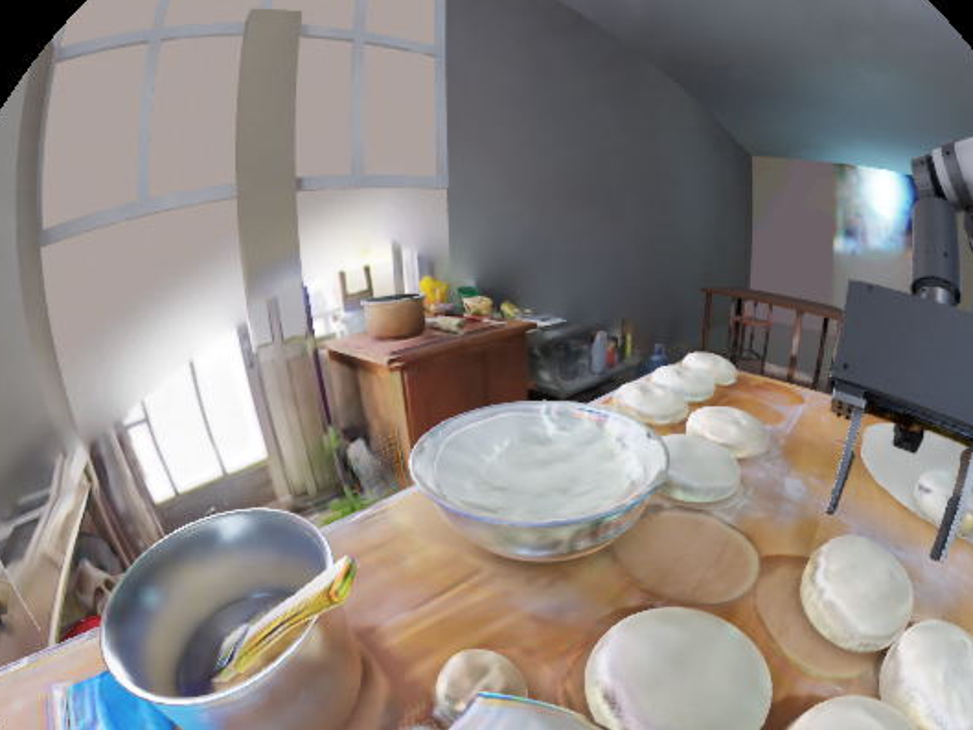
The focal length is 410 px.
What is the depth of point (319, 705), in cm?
14.4
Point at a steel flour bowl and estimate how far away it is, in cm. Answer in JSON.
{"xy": [596, 469], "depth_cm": 34.7}
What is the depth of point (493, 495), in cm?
31.6
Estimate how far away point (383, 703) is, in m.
0.180
